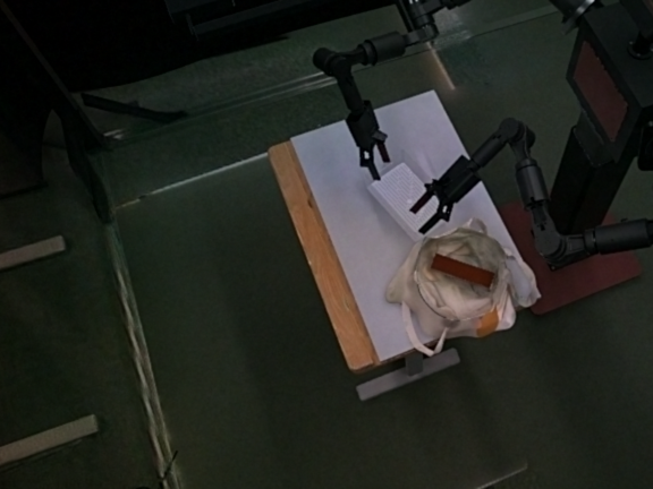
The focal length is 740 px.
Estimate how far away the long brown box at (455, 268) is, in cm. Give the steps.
Actual span ≈ 18.3 cm
Edge pixels: (432, 261), (493, 281)
Span in the image = √((493 - 432)² + (281 - 261)²) = 64 px
Distance from the camera = focal length × actual span / span in the image = 740 × 18.3 / 64 = 211.6 cm
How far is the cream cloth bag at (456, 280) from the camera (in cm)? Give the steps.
Actual span ≈ 32.2 cm
Edge pixels: (430, 236), (488, 334)
Span in the image = √((488 - 430)² + (334 - 236)²) = 114 px
Distance from the camera = focal length × actual span / span in the image = 740 × 32.2 / 114 = 209.0 cm
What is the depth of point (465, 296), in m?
2.14
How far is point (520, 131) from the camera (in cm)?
192.0
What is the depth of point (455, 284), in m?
2.16
